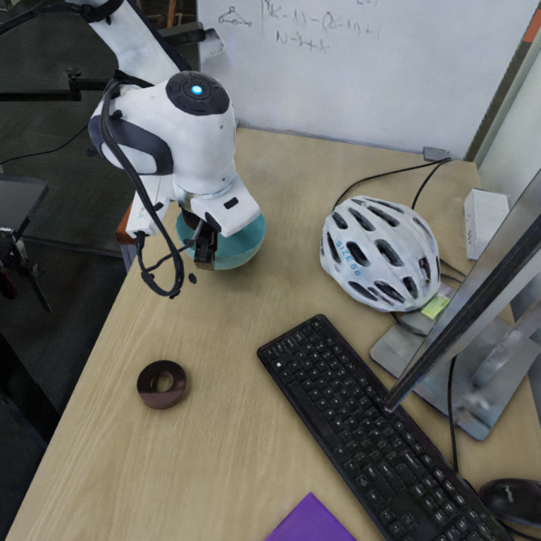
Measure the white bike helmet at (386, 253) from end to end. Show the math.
Actual size ≈ 21.7 cm
Edges: (319, 253), (438, 253)
Size in the image = 438 − 319 = 119 px
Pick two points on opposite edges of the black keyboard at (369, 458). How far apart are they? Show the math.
Actual size ≈ 14.0 cm
Edges: (343, 480), (414, 421)
Size in the image = √((414 − 343)² + (480 − 421)²) = 92 px
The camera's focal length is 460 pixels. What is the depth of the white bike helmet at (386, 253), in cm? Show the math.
Depth = focal length × actual size ÷ size in the image = 460 × 21.7 ÷ 119 = 83.9 cm
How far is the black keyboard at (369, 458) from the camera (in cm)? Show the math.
Depth = focal length × actual size ÷ size in the image = 460 × 14.0 ÷ 92 = 70.0 cm
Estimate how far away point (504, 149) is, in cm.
120.3
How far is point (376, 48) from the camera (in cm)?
105.1
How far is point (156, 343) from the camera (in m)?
0.770
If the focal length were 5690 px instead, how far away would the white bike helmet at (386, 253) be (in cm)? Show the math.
Depth = focal length × actual size ÷ size in the image = 5690 × 21.7 ÷ 119 = 1037.6 cm
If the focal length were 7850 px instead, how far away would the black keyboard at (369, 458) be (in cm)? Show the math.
Depth = focal length × actual size ÷ size in the image = 7850 × 14.0 ÷ 92 = 1194.6 cm
